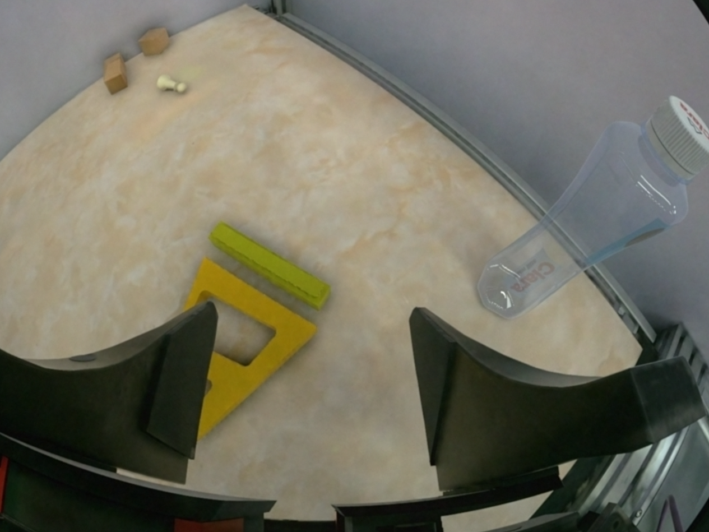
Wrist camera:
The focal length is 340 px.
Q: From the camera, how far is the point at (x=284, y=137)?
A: 306 millimeters.
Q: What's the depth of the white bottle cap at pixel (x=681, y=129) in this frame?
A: 75 millimeters.
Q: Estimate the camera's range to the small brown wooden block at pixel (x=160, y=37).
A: 347 millimeters.
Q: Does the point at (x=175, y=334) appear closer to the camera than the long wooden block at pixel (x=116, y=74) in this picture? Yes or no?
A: Yes.
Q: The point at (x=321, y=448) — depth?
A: 209 millimeters.
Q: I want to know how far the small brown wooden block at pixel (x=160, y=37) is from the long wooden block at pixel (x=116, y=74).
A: 89 millimeters.
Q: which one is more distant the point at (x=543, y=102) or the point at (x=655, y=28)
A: The point at (x=543, y=102).
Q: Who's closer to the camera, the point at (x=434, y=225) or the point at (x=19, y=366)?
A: The point at (x=19, y=366).
